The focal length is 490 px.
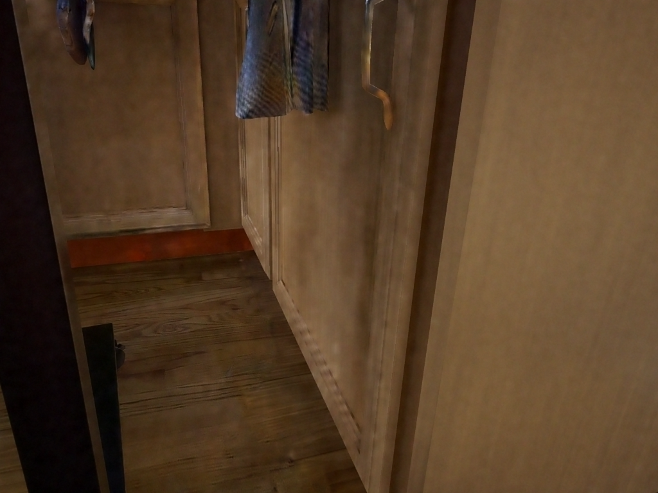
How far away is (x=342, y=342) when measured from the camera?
1.960ft

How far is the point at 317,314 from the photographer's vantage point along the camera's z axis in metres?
0.70

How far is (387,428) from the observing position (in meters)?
0.49

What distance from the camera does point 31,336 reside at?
1.107 ft

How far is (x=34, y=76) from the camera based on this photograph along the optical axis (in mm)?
325

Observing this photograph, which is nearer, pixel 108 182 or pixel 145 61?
pixel 145 61

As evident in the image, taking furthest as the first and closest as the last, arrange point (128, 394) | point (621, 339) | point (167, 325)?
point (167, 325), point (128, 394), point (621, 339)

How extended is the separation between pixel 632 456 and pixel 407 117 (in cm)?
56.9

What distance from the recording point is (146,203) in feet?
3.91

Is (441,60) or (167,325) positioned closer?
(441,60)

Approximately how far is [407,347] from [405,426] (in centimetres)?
8.7

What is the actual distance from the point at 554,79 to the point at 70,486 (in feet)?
1.64

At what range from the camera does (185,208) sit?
122.7 cm

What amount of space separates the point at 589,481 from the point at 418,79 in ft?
1.88

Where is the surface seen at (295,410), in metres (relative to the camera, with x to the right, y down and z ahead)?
(-0.057, 0.279, 0.825)

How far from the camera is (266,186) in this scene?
931 mm

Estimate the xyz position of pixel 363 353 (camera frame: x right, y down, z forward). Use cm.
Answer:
(3.8, 11.8, 53.4)
